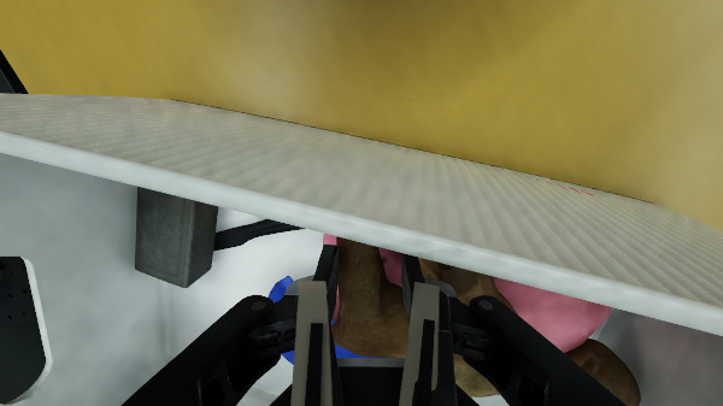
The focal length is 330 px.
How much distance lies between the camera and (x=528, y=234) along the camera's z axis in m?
0.093

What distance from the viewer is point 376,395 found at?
0.090 metres

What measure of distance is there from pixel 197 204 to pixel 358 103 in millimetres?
135

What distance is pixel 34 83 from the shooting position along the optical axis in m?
0.263

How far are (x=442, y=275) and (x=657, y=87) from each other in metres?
0.163

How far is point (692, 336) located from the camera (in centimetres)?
17.1

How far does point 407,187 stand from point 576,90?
0.485ft

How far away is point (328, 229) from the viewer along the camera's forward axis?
73 millimetres

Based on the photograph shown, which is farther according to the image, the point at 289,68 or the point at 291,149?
the point at 289,68

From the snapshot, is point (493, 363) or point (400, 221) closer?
point (400, 221)

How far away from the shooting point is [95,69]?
0.248 m

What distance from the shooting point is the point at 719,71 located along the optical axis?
0.175 metres

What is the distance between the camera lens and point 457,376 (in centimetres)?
22.0

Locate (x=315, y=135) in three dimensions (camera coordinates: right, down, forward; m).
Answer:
(-0.026, -0.038, 0.184)

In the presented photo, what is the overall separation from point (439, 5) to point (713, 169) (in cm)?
19.0

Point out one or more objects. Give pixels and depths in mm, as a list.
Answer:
- black plastic knife [234,237]: 267 mm

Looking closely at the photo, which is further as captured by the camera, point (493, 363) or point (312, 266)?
point (312, 266)

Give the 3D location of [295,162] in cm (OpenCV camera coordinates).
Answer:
(-2.4, -1.5, 11.9)
